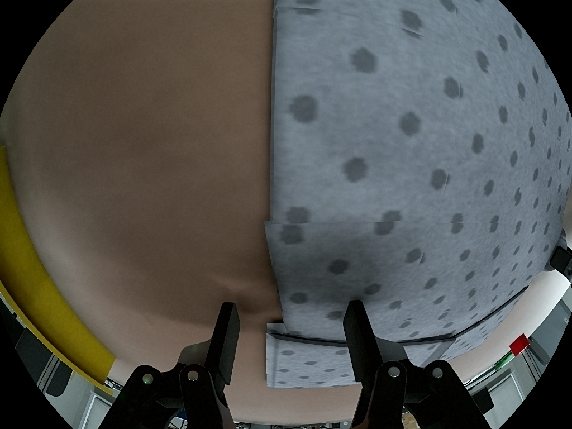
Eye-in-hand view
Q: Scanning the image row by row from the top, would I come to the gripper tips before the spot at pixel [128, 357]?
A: Yes.
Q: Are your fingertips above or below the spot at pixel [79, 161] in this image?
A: In the image, the fingertips are below the spot at pixel [79, 161].
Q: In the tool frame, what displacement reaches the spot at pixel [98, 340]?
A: The fingertips will meet the spot at pixel [98, 340] after a gripper-frame move of 286 millimetres to the left, 160 millimetres down and 14 millimetres forward.
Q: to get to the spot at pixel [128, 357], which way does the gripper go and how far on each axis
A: Move the gripper 227 millimetres to the left, 175 millimetres down and 14 millimetres forward.
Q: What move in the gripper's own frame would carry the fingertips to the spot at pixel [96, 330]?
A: The spot at pixel [96, 330] is 250 millimetres to the left, 117 millimetres down and 11 millimetres forward.
